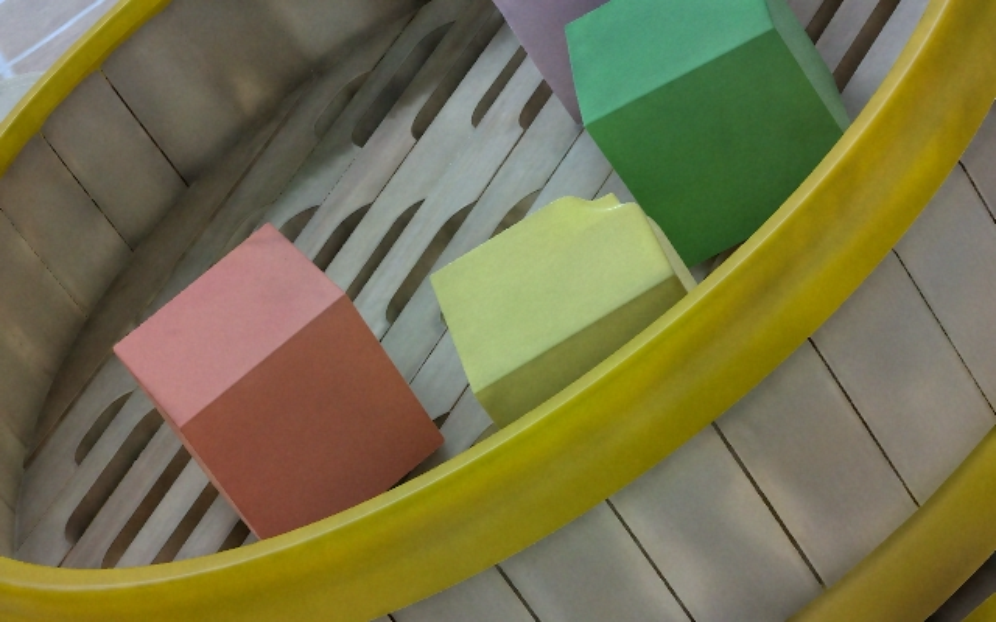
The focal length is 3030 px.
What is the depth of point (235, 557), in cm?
43.2
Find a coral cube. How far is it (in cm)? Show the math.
Pixel: (221, 381)
Opposite edges: (191, 457), (367, 326)
Size in the image = sqrt((367 - 191)^2 + (457 - 326)^2) = 219 px
Real size ≈ 3.5 cm
Distance from the camera = focal length * real size / size in the image = 3030 * 3.5 / 219 = 48.4 cm
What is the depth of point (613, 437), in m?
0.42
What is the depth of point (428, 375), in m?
0.52
